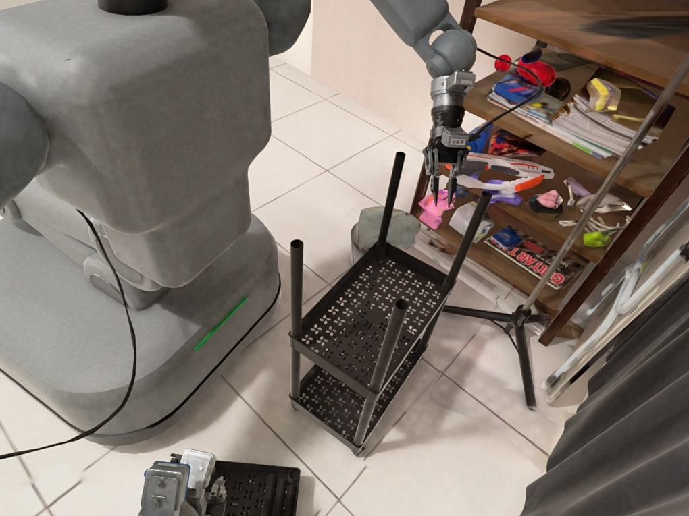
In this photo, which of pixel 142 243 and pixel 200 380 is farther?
pixel 200 380

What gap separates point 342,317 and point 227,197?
332 mm

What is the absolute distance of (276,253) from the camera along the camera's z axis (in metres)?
1.041

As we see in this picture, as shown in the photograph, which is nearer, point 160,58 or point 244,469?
point 160,58

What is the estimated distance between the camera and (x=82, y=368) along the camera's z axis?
75.3 centimetres

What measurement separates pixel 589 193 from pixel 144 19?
1.046 m

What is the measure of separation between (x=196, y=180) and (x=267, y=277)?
46.0 cm

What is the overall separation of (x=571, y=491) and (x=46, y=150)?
80.1 centimetres

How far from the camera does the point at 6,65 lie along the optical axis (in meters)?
0.398

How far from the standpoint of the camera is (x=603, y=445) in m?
0.607

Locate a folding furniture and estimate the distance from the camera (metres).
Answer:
[660,276], 0.763 metres

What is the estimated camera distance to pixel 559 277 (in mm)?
1144

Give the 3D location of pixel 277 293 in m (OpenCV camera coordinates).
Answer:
(-0.173, 0.091, 1.110)

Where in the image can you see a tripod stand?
(519, 318)

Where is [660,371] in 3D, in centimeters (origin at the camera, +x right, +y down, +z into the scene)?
(45.1, 16.2, 61.6)

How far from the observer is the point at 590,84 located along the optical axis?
88.4cm

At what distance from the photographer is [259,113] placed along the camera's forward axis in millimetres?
614

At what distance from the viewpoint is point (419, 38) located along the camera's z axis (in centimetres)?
84.2

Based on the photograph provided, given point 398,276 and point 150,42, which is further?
point 398,276

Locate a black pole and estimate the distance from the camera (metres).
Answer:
(476, 222), 0.767 metres
